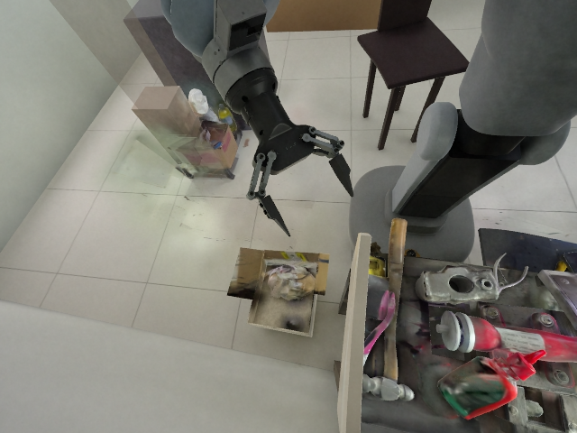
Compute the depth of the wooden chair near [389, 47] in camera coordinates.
127 cm

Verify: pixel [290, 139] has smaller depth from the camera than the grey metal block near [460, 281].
yes

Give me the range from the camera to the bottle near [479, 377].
35 cm

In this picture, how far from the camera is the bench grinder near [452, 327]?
36 cm

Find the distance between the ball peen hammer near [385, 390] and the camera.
38 cm

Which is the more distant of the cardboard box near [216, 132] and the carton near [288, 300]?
the cardboard box

